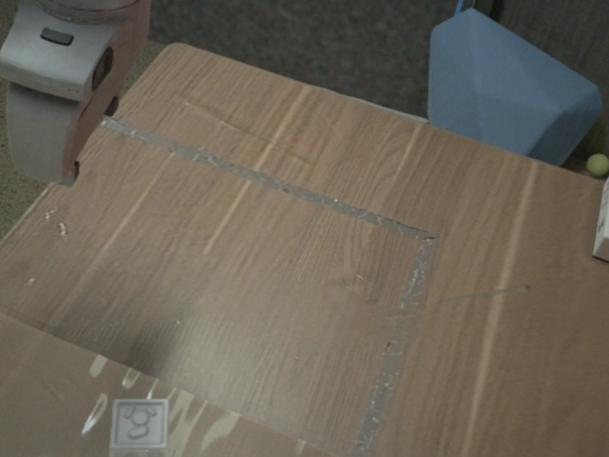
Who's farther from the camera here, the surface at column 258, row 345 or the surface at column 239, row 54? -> The surface at column 239, row 54
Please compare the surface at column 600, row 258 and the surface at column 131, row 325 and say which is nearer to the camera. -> The surface at column 131, row 325
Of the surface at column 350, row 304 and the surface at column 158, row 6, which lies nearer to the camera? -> The surface at column 350, row 304
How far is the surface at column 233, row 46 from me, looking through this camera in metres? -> 2.59m
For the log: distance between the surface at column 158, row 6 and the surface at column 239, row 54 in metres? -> 0.28m
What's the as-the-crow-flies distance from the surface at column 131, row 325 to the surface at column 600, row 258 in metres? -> 0.59m
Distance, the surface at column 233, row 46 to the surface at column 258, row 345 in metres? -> 1.81m
